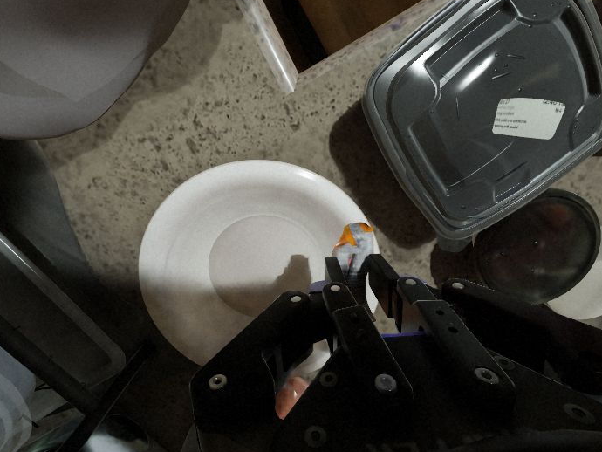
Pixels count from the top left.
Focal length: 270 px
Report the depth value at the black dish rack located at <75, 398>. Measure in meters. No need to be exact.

0.23

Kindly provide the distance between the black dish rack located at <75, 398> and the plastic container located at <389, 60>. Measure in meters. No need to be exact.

0.37

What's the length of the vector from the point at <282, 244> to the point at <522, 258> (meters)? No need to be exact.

0.22

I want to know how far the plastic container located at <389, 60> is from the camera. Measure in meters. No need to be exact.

0.18

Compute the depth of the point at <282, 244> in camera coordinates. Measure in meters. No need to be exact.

0.28

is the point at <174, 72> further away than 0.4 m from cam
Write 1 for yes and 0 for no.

0

